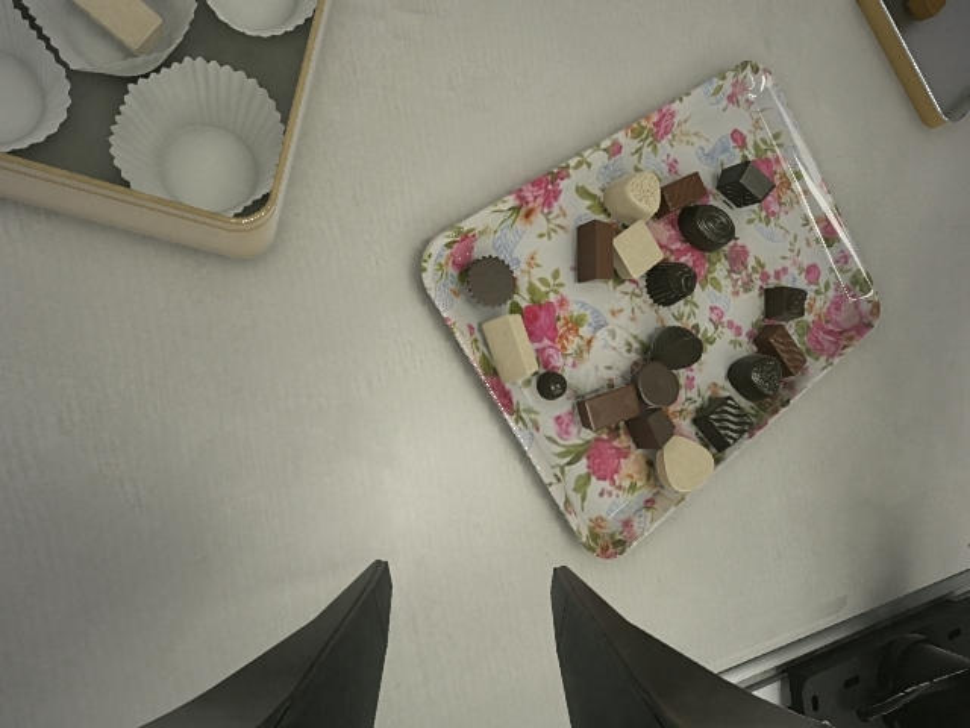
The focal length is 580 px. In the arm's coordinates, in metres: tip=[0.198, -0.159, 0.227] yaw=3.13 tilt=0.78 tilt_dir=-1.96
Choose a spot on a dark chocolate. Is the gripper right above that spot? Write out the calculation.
Dark chocolate: pixel (747, 382)
Going straight down, the gripper lands at: (353, 467)
Offset right in the picture ≈ 0.247 m
Offset up in the picture ≈ 0.038 m
Picture right, in the arm's axes = (cos(yaw), sin(yaw)) = (cos(3.13), sin(3.13)) = (-1.000, 0.012)
Picture up, in the arm's axes = (-sin(yaw), cos(yaw)) = (-0.012, -1.000)
Move = offset right × picture right + offset up × picture up = 0.247 × (-1.000, 0.012) + 0.038 × (-0.012, -1.000) = (-0.247, -0.035) m
Goal = tip + move = (0.198, -0.159) + (-0.247, -0.035) = (-0.049, -0.194) m
Distance to move = √((-0.247)² + (-0.035)²) = 0.249 m
Lined up (within 0.02 m)? 0.249 ≥ 0.02, so no
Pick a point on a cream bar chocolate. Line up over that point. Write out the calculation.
Cream bar chocolate: pixel (519, 366)
Going straight down, the gripper lands at: (353, 467)
Offset right in the picture ≈ 0.084 m
Offset up in the picture ≈ 0.050 m
Picture right, in the arm's axes = (cos(yaw), sin(yaw)) = (cos(3.13), sin(3.13)) = (-1.000, 0.012)
Picture up, in the arm's axes = (-sin(yaw), cos(yaw)) = (-0.012, -1.000)
Move = offset right × picture right + offset up × picture up = 0.084 × (-1.000, 0.012) + 0.050 × (-0.012, -1.000) = (-0.085, -0.049) m
Goal = tip + move = (0.198, -0.159) + (-0.085, -0.049) = (0.113, -0.208) m
Distance to move = √((-0.085)² + (-0.049)²) = 0.098 m
Lined up before moving (within 0.02 m)? 0.098 ≥ 0.02, so no
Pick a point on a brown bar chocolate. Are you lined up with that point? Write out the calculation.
Brown bar chocolate: pixel (591, 255)
Going straight down, the gripper lands at: (353, 467)
Offset right in the picture ≈ 0.135 m
Offset up in the picture ≈ 0.114 m
Picture right, in the arm's axes = (cos(yaw), sin(yaw)) = (cos(3.13), sin(3.13)) = (-1.000, 0.012)
Picture up, in the arm's axes = (-sin(yaw), cos(yaw)) = (-0.012, -1.000)
Move = offset right × picture right + offset up × picture up = 0.135 × (-1.000, 0.012) + 0.114 × (-0.012, -1.000) = (-0.136, -0.112) m
Goal = tip + move = (0.198, -0.159) + (-0.136, -0.112) = (0.062, -0.271) m
Distance to move = √((-0.136)² + (-0.112)²) = 0.176 m
Lined up (within 0.02 m)? 0.176 ≥ 0.02, so no
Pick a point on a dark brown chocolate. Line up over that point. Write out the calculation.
Dark brown chocolate: pixel (644, 428)
Going straight down, the gripper lands at: (353, 467)
Offset right in the picture ≈ 0.166 m
Offset up in the picture ≈ 0.013 m
Picture right, in the arm's axes = (cos(yaw), sin(yaw)) = (cos(3.13), sin(3.13)) = (-1.000, 0.012)
Picture up, in the arm's axes = (-sin(yaw), cos(yaw)) = (-0.012, -1.000)
Move = offset right × picture right + offset up × picture up = 0.166 × (-1.000, 0.012) + 0.013 × (-0.012, -1.000) = (-0.166, -0.011) m
Goal = tip + move = (0.198, -0.159) + (-0.166, -0.011) = (0.032, -0.170) m
Distance to move = √((-0.166)² + (-0.011)²) = 0.166 m
Lined up before moving (within 0.02 m)? 0.166 ≥ 0.02, so no
